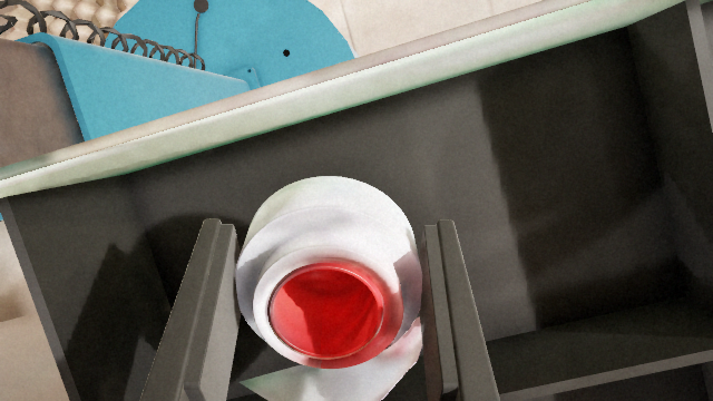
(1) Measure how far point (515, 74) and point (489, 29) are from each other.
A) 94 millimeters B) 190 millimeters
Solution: A) 94 millimeters
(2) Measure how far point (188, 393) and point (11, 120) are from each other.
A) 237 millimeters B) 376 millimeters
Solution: B) 376 millimeters
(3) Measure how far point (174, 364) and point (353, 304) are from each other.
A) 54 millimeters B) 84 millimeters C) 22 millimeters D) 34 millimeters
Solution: A) 54 millimeters
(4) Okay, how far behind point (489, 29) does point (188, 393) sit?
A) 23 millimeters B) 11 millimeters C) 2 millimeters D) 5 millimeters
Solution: A) 23 millimeters
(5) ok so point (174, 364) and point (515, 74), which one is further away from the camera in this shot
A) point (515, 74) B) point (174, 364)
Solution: A) point (515, 74)
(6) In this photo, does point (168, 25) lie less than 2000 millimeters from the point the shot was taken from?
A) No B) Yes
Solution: B) Yes
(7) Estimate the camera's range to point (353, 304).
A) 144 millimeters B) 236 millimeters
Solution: A) 144 millimeters
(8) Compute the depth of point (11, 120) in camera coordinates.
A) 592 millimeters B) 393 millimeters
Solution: B) 393 millimeters
